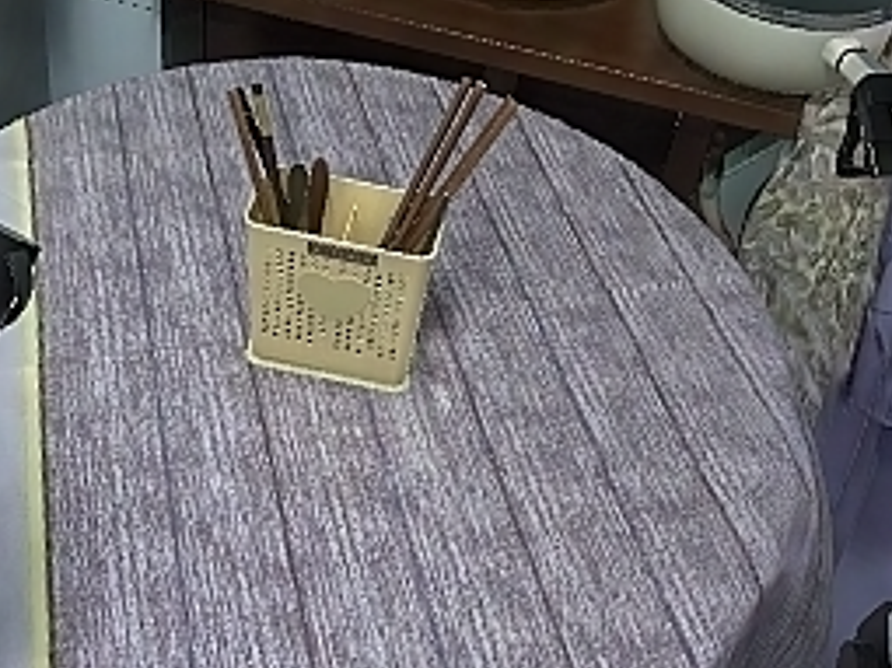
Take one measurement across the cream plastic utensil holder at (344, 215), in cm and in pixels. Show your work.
True span: about 13.8 cm
Edges: (248, 260), (425, 297)
Apparent span = sqrt((425 - 248)^2 + (297 - 260)^2) = 181 px
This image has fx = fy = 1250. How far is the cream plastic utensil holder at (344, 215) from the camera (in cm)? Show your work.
Distance = focal length * true span / apparent span = 1250 * 13.8 / 181 = 95.3 cm
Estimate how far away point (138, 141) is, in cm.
123.0
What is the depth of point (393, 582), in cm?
89.2
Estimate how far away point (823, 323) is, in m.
1.499
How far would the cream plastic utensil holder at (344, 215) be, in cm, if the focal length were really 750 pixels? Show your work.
Distance = focal length * true span / apparent span = 750 * 13.8 / 181 = 57.2 cm
